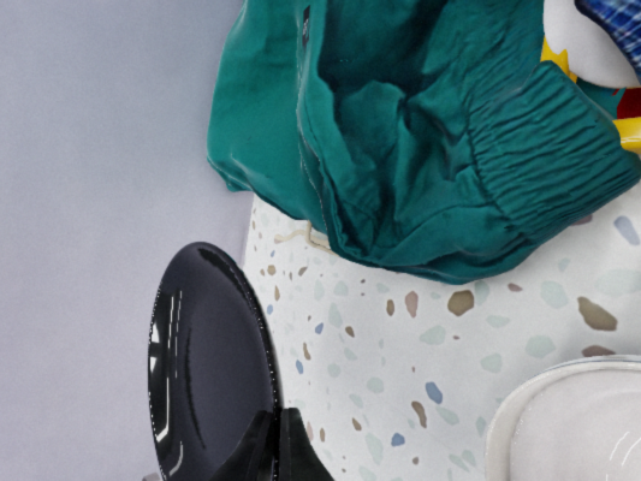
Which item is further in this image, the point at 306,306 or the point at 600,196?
the point at 306,306

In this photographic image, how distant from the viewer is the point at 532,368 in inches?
8.00

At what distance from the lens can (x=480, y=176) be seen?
0.529 feet

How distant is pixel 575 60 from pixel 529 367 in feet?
0.536

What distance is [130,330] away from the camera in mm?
402

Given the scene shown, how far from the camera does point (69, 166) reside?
0.325 meters

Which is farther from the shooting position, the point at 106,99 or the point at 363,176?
the point at 106,99

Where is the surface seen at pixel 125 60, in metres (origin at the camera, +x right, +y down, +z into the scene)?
(-0.213, -0.196, 0.339)

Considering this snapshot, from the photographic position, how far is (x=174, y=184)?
40.1cm

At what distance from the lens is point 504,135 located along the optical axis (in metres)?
0.148

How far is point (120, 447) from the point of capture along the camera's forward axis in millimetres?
427

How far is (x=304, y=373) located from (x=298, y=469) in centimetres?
28.0

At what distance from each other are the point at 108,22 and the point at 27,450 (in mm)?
489

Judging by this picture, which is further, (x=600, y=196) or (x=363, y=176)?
(x=363, y=176)

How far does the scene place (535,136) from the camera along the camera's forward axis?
13.8 cm

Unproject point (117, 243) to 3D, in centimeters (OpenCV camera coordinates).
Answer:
(-24.4, 0.4, 37.1)

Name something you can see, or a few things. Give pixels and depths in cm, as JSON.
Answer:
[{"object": "yellow basket", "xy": [637, 130], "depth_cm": 12.6}]

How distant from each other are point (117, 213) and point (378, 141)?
0.319 meters
